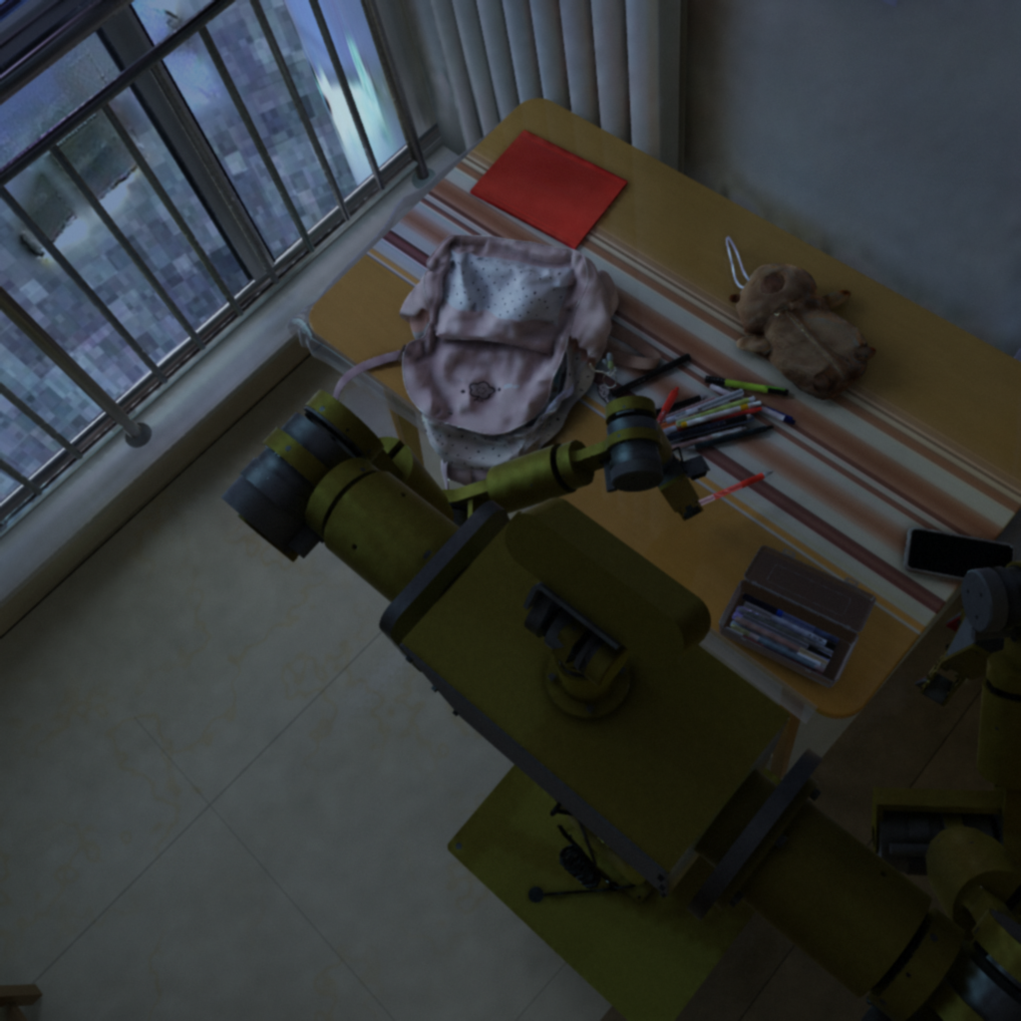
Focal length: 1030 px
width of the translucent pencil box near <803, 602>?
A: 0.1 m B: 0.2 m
B
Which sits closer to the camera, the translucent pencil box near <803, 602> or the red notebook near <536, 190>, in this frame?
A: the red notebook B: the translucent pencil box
B
